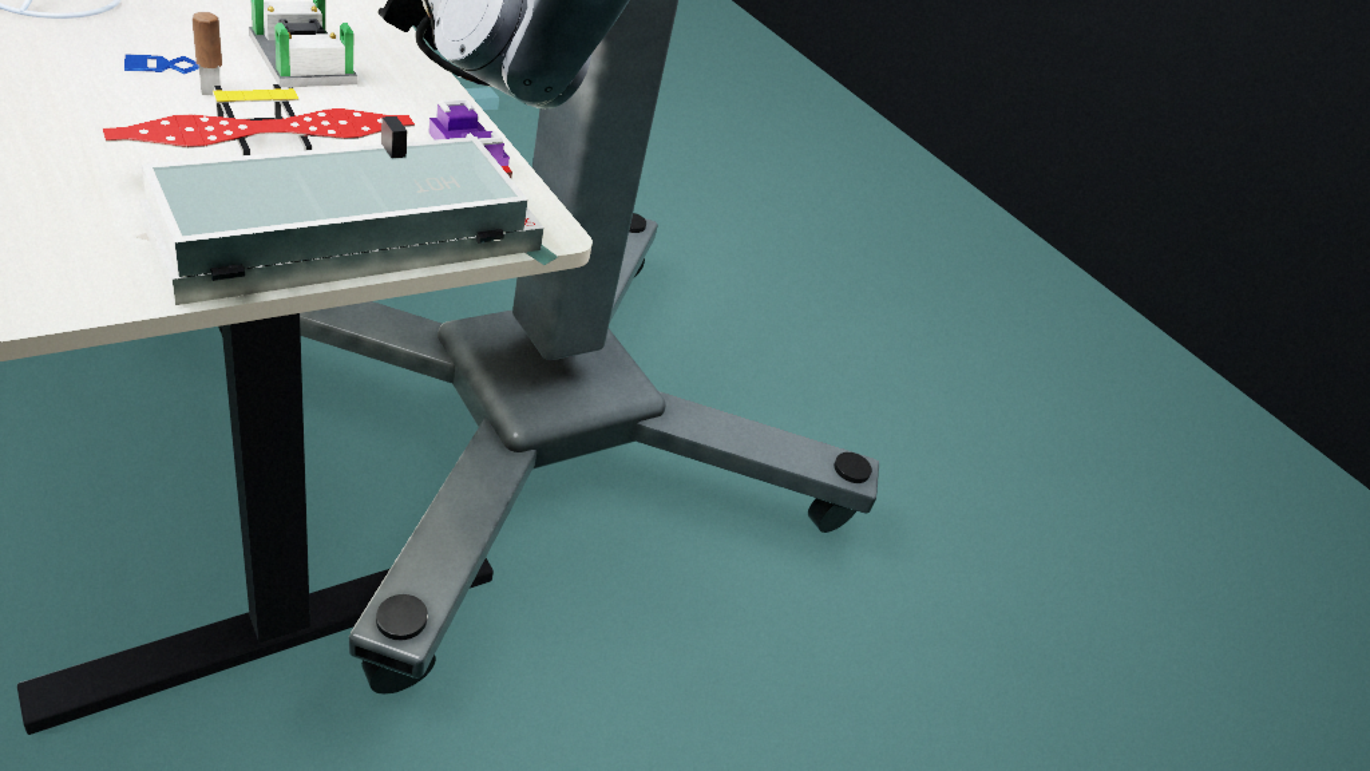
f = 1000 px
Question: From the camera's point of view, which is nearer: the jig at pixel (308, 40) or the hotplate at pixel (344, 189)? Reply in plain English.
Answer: That's the hotplate.

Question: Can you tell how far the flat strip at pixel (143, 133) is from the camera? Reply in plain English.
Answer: Approximately 87.4 cm.

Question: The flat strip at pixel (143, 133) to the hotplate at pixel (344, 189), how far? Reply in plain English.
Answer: About 19.0 cm, straight-line.

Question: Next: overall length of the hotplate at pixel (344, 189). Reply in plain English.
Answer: 30.9 cm.

